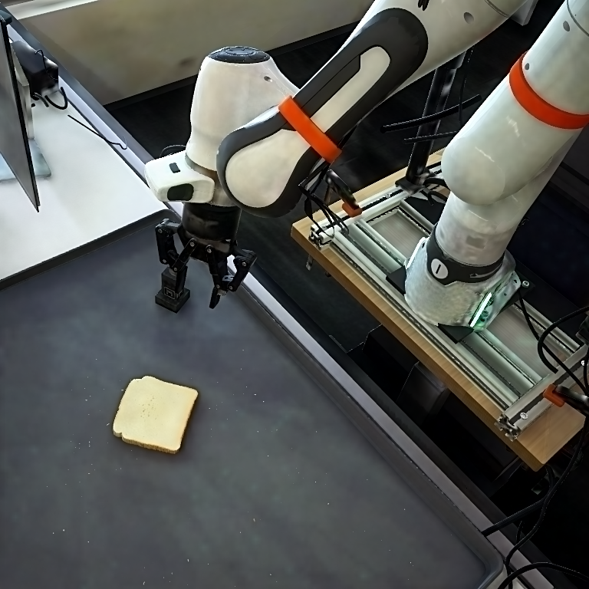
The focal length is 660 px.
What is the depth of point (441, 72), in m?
1.112
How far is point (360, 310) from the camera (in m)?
2.117
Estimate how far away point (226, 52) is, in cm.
73.6
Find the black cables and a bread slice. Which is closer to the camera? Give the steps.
Black cables: pixel (508, 580), depth ≈ 86.6 cm
Bread slice: pixel (143, 407), depth ≈ 95.5 cm
Depths: 86.6 < 95.5
Closer: black cables
